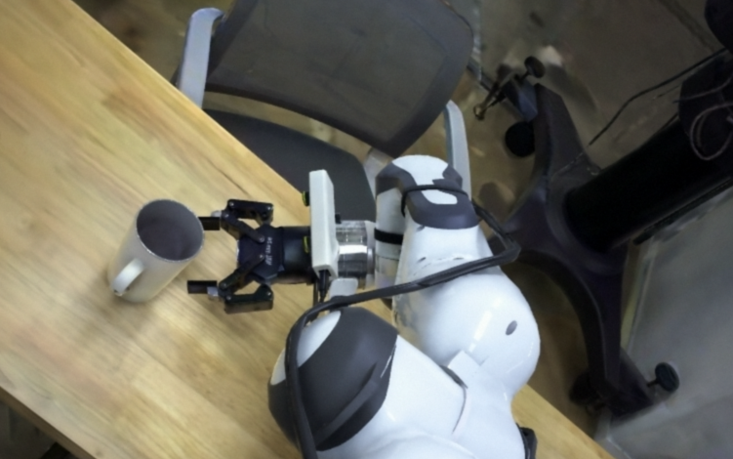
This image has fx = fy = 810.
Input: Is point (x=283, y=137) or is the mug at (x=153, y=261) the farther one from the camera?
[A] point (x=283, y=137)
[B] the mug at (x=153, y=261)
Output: A
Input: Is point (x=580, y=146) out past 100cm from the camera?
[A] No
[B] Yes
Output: B
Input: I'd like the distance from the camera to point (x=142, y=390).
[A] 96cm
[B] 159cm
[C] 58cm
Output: A
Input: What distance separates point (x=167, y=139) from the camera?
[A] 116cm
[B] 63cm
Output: A
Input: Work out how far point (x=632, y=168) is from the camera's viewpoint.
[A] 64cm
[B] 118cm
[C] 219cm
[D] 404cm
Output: C
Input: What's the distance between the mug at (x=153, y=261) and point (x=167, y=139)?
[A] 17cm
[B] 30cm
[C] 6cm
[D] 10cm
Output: B
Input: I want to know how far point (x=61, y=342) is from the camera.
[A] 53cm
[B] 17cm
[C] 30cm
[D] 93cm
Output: D
